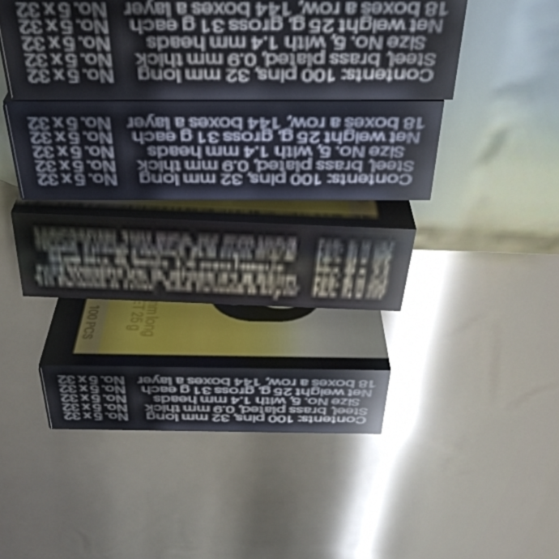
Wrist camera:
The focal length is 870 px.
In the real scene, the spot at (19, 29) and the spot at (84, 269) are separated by 0.042 m, point to point.
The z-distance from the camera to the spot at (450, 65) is 0.127 m.
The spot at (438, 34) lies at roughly 0.124 m from the camera.
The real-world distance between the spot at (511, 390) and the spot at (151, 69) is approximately 0.153 m.
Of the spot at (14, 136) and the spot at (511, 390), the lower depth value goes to the spot at (14, 136).
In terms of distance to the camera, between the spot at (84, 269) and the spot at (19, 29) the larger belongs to the spot at (84, 269).
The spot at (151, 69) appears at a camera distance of 0.126 m.
